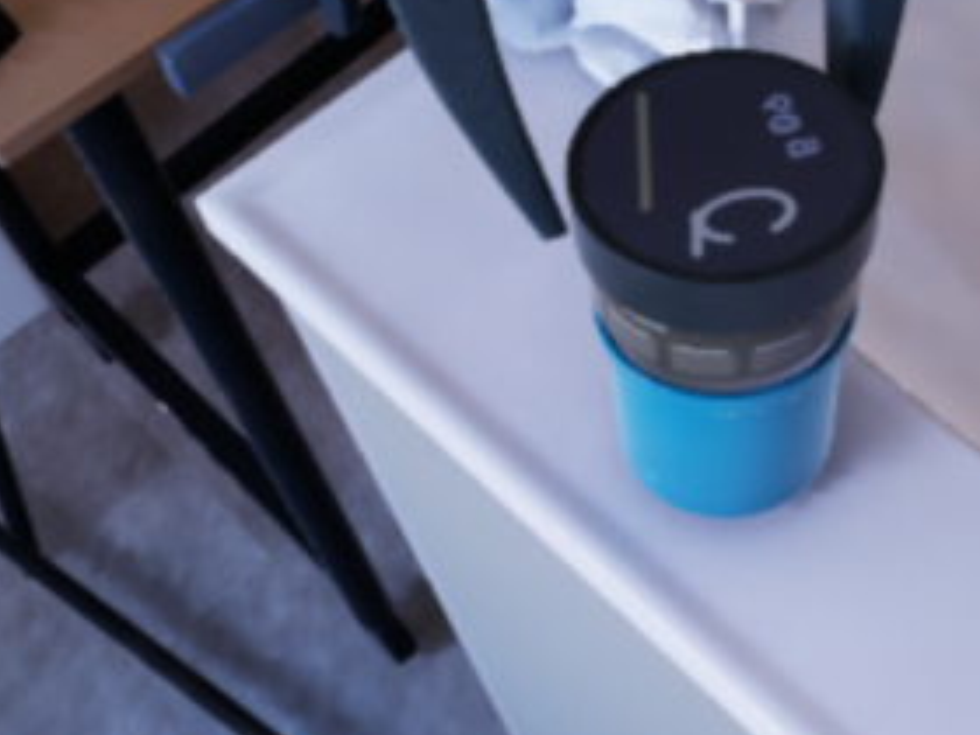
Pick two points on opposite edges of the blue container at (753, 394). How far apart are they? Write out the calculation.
Real span ≈ 6.1 cm
Edge pixels: (616, 398), (835, 392)
Span in the image = sqrt((835 - 616)^2 + (398 - 392)^2) = 219 px
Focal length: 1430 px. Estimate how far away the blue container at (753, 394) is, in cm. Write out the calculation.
Distance from the camera = focal length * real span / span in the image = 1430 * 6.1 / 219 = 39.8 cm
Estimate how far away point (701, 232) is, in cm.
33.1
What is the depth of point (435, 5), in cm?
32.9
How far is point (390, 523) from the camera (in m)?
1.35
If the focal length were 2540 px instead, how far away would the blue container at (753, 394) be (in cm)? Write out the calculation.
Distance from the camera = focal length * real span / span in the image = 2540 * 6.1 / 219 = 70.7 cm
